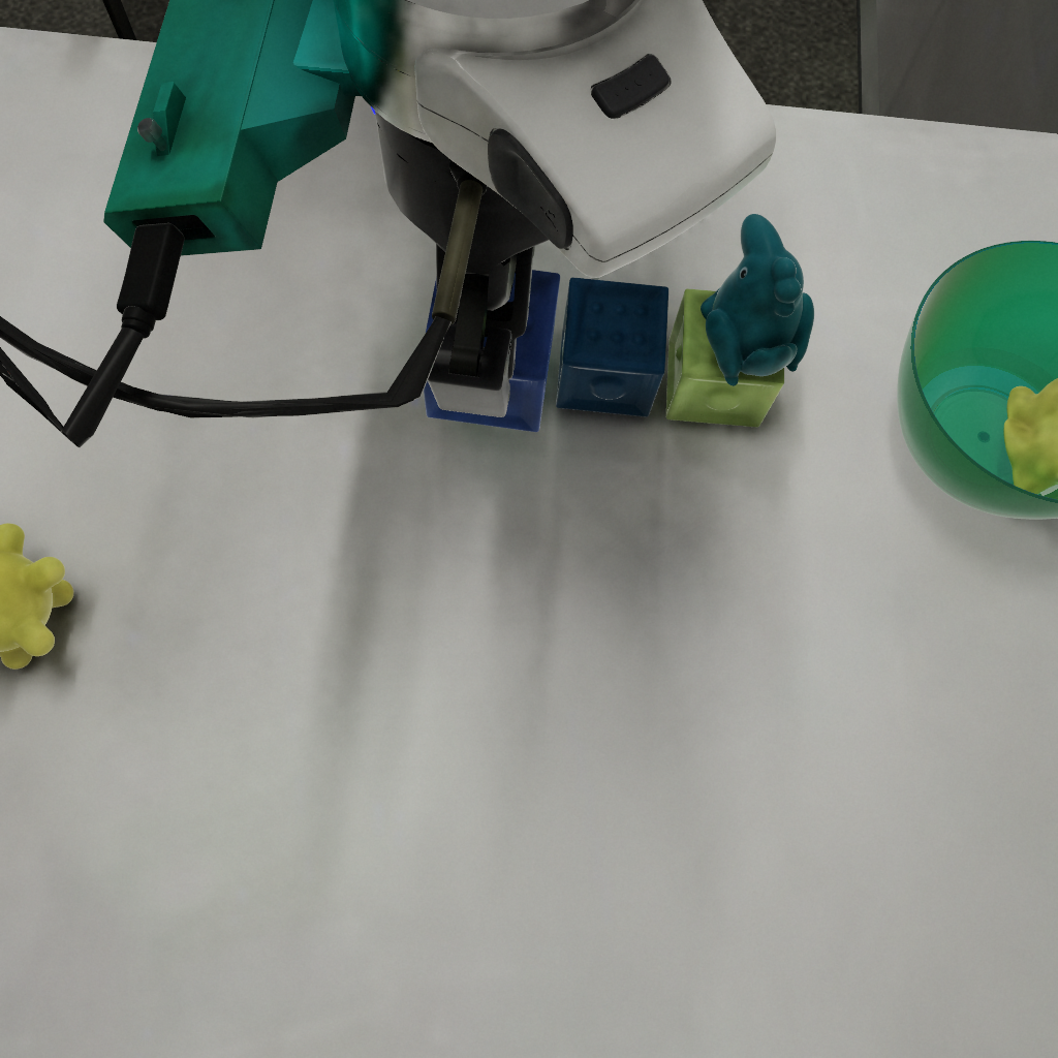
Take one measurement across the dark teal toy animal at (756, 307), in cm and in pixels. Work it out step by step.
Actual size ≈ 6.8 cm
Edges: (740, 241), (773, 373)
Size in the image = sqrt((773 - 740)^2 + (373 - 241)^2) = 136 px
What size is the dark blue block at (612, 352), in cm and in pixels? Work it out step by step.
Actual size ≈ 7.4 cm
Edges: (607, 413), (620, 282)
Size in the image = sqrt((620 - 607)^2 + (413 - 282)^2) = 132 px
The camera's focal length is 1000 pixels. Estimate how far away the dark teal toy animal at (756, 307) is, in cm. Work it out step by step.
Distance = focal length * actual size / size in the image = 1000 * 6.8 / 136 = 50.0 cm
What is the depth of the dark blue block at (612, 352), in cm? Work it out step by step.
Distance = focal length * actual size / size in the image = 1000 * 7.4 / 132 = 56.1 cm
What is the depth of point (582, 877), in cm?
48.8
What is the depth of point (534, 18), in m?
0.23
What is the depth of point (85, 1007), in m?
0.46
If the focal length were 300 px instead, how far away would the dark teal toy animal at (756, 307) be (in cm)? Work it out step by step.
Distance = focal length * actual size / size in the image = 300 * 6.8 / 136 = 15.0 cm
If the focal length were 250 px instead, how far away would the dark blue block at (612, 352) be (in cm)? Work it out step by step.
Distance = focal length * actual size / size in the image = 250 * 7.4 / 132 = 14.0 cm
